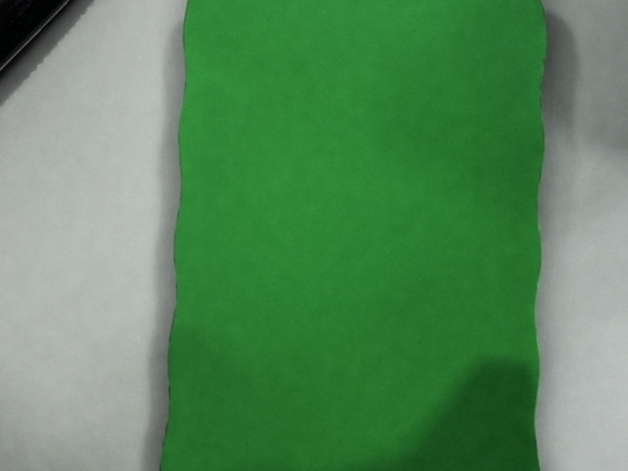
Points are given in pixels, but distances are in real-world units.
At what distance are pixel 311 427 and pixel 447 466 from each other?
2.1 centimetres

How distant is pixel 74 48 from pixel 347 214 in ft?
0.199

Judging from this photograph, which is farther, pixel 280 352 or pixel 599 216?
pixel 599 216

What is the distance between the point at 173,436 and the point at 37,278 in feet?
0.138

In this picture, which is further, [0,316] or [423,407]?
[0,316]

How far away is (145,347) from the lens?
16.6cm

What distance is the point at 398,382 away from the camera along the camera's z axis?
144mm

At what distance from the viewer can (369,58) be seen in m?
0.151

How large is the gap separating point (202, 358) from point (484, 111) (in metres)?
0.056

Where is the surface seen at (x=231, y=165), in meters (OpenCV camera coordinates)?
(-0.012, -0.010, 0.149)

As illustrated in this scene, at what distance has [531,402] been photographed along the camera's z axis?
0.142 meters

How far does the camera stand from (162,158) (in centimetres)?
17.0

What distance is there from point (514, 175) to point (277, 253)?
37 millimetres

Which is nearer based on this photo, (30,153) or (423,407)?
(423,407)

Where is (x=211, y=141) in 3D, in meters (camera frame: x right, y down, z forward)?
(-0.015, -0.014, 0.150)

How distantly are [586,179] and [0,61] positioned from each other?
0.327ft

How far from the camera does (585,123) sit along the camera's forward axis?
0.551 ft

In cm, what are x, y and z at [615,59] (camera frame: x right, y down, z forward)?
(5.2, -3.0, 16.9)

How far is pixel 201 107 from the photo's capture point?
0.151 metres

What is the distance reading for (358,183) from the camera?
0.486ft

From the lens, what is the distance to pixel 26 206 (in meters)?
0.170
